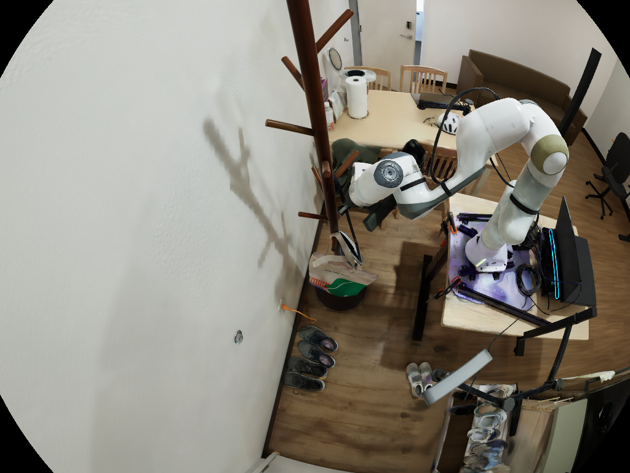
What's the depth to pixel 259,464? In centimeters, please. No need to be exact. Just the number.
106
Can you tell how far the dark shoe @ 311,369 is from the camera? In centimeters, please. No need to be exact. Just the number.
153
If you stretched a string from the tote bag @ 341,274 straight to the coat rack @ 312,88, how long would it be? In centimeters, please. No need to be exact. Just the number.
102
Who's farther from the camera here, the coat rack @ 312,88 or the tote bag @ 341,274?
tote bag
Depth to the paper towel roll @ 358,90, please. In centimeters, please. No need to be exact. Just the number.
138
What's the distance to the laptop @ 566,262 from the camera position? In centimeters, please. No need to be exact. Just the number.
61
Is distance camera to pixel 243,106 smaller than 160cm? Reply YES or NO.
YES
